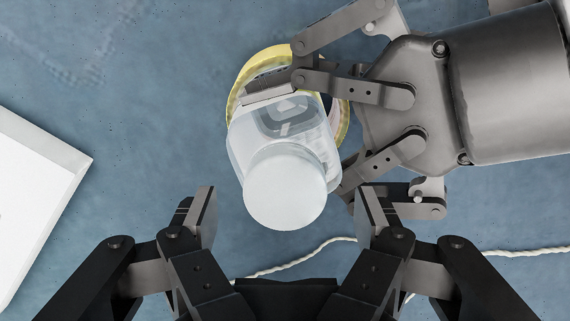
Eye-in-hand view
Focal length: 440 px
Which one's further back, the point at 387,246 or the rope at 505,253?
The rope at 505,253
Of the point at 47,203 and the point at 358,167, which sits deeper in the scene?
The point at 47,203
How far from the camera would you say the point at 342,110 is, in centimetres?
Approximately 32.4 centimetres
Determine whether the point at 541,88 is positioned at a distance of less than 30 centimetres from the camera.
Yes
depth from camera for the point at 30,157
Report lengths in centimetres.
Approximately 35.6 centimetres
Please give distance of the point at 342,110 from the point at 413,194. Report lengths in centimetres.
Approximately 8.6 centimetres
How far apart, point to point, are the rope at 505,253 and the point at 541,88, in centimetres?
Approximately 28.7 centimetres
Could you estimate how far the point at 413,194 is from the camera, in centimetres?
Approximately 27.1 centimetres
